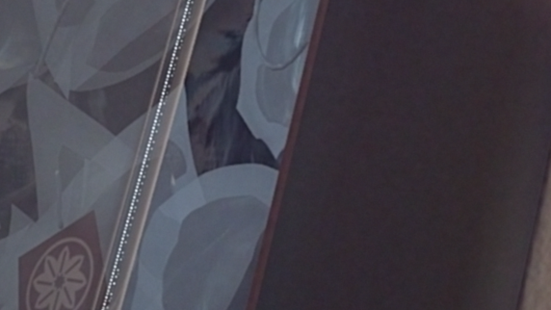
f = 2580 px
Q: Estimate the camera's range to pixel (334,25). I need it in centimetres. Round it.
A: 43 cm
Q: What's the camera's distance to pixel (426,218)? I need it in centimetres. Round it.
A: 44 cm
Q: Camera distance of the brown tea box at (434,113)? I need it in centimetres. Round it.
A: 44 cm
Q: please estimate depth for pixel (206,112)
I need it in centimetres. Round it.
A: 48 cm
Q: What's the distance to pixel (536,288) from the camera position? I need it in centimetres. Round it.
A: 46 cm
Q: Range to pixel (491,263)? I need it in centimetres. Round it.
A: 45 cm
